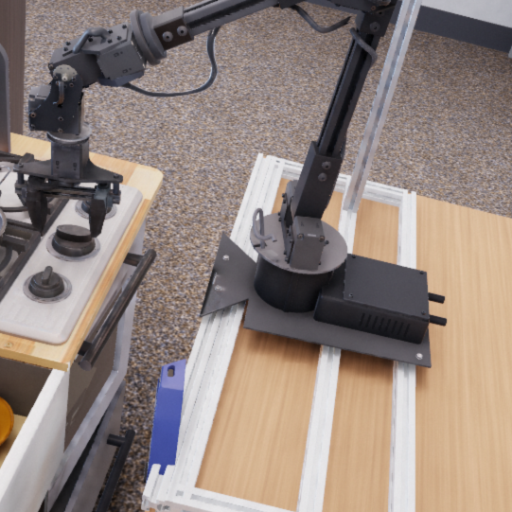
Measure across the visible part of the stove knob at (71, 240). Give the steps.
Actual size: about 4.5 cm
Edges: (52, 240), (94, 240)
Size in the image = 94 - 52 = 42 px
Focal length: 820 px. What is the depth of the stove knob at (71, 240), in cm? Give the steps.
Distance from the camera = focal length * actual size / size in the image = 820 * 4.5 / 42 = 87.9 cm
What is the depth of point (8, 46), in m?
1.573
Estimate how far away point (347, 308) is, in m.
0.861
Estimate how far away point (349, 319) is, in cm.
86.9
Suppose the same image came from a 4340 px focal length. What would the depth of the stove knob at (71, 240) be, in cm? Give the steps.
Distance from the camera = focal length * actual size / size in the image = 4340 * 4.5 / 42 = 465.0 cm
